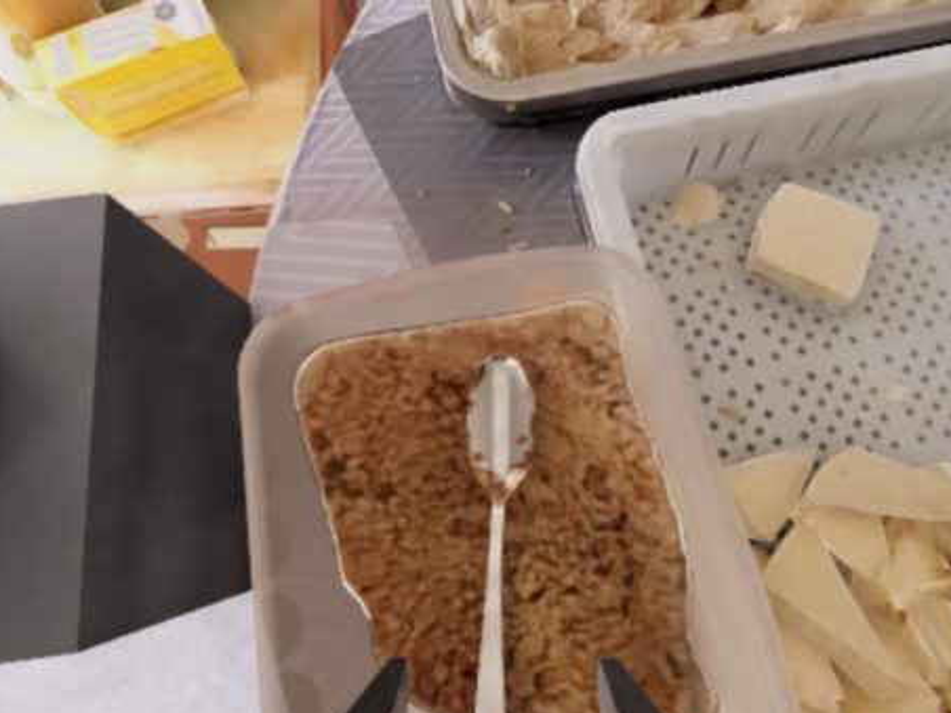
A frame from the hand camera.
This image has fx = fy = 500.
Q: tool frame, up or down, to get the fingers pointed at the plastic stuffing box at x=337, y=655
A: down
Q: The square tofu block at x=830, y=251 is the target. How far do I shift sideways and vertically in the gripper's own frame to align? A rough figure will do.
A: 16 cm right, 9 cm up
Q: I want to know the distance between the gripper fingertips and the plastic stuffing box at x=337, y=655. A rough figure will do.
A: 9 cm
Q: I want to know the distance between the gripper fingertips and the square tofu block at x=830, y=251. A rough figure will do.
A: 24 cm
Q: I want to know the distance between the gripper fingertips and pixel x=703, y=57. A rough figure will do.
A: 27 cm
